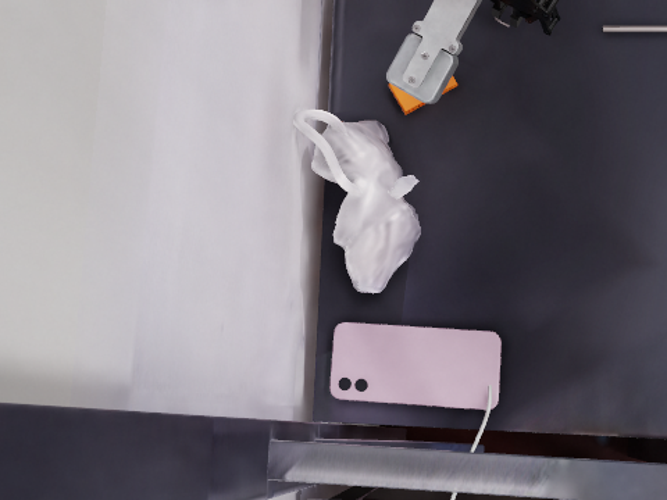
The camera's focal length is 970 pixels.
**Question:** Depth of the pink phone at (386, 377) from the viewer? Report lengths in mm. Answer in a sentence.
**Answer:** The distance between the lens and the pink phone at (386, 377) is 869mm.

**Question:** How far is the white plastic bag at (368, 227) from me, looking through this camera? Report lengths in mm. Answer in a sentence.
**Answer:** The white plastic bag at (368, 227) sits 846mm from the camera.

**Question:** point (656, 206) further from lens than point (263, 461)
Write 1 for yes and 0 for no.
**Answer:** 1

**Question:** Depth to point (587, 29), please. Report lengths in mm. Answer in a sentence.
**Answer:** Point (587, 29) appears at a camera distance of 907mm.

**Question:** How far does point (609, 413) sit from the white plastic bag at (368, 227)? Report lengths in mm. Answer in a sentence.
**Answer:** The direct distance between the white plastic bag at (368, 227) and point (609, 413) works out to 268mm.

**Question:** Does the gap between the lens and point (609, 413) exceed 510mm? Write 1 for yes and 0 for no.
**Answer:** 1

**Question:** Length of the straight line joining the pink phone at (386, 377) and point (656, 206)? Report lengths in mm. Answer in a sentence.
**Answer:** As the crow flies, the pink phone at (386, 377) to point (656, 206) is 290mm.

